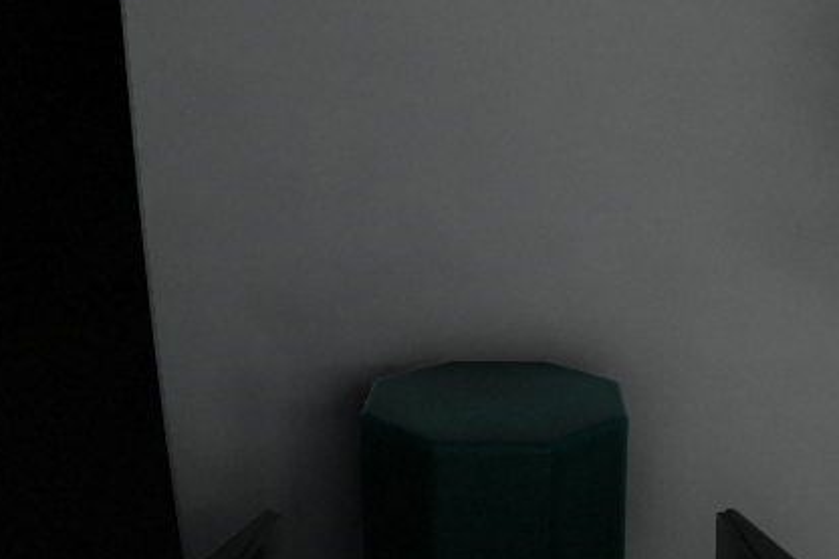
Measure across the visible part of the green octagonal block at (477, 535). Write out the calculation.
Physical size: about 3.7 cm
Edge pixels: (361, 535), (625, 535)
Size in the image = 625 - 361 = 264 px
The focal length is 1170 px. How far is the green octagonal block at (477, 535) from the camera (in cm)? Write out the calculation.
Depth = focal length * physical size / size in the image = 1170 * 3.7 / 264 = 16.4 cm
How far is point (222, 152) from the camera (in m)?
0.18
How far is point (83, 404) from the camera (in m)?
0.92
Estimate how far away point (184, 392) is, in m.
0.19
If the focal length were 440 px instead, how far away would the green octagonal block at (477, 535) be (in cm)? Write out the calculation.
Depth = focal length * physical size / size in the image = 440 * 3.7 / 264 = 6.2 cm
